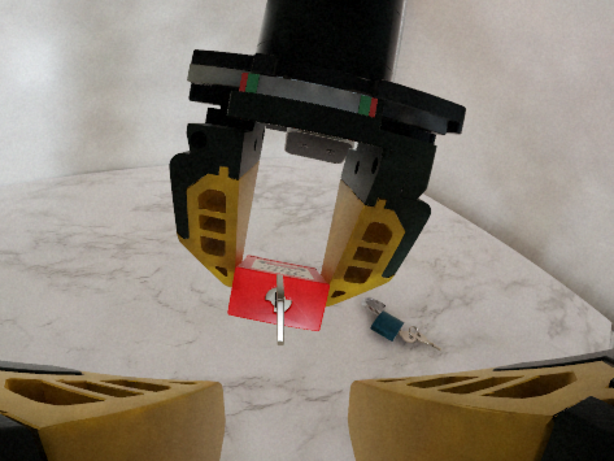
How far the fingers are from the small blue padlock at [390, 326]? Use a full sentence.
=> The gap between the jaw tips and the small blue padlock at [390, 326] is about 209mm.
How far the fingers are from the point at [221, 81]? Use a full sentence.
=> The gap between the jaw tips and the point at [221, 81] is about 98mm.
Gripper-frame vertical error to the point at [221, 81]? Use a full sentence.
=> For the arm to point straight at the point at [221, 81], its up/down shift in the gripper's own frame is 94mm up.
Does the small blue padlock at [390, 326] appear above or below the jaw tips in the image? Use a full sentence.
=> In the image, the small blue padlock at [390, 326] is above the jaw tips.
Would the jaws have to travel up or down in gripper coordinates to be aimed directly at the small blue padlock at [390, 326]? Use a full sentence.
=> To aim directly at the small blue padlock at [390, 326], the end effector must shift, in its own frame, down.
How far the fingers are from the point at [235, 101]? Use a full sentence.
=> The gap between the jaw tips and the point at [235, 101] is about 87mm.
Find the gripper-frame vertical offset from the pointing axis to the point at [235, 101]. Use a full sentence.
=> The up/down offset of the point at [235, 101] from the tool axis, in gripper coordinates, is 85mm up.
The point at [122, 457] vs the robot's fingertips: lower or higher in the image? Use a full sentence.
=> The point at [122, 457] is lower in the image.
